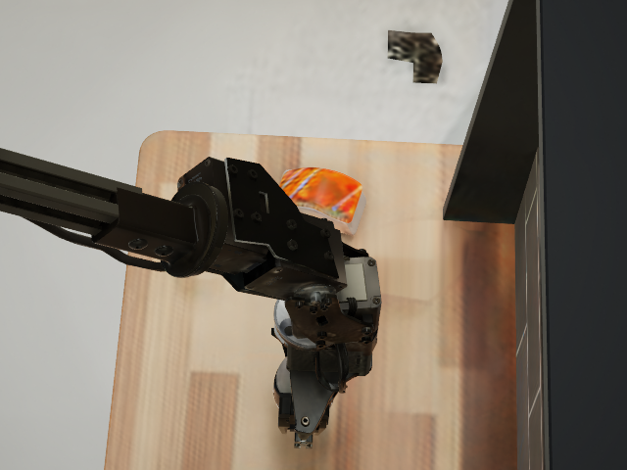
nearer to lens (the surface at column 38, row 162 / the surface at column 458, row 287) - The surface at column 38, row 162
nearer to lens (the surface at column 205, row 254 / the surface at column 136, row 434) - The surface at column 205, row 254
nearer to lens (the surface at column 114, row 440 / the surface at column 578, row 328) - The surface at column 578, row 328
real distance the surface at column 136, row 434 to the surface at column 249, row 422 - 68 mm
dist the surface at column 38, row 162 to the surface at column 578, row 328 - 249 mm
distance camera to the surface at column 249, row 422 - 1037 mm
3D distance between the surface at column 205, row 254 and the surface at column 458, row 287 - 324 mm
